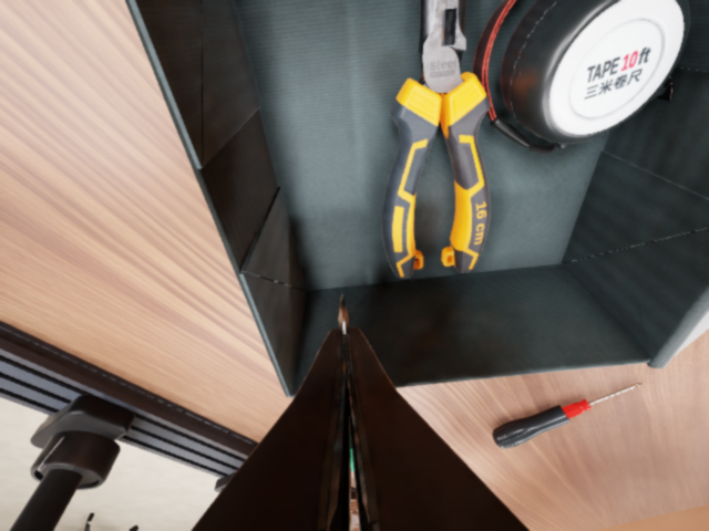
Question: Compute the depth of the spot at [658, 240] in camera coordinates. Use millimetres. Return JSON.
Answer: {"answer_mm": 144}

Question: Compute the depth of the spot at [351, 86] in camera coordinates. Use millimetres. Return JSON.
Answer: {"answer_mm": 147}

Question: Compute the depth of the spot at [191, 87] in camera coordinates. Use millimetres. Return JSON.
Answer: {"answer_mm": 87}

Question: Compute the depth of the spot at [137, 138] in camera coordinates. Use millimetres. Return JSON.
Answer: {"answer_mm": 158}

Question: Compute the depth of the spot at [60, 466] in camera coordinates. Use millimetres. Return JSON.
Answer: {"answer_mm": 245}

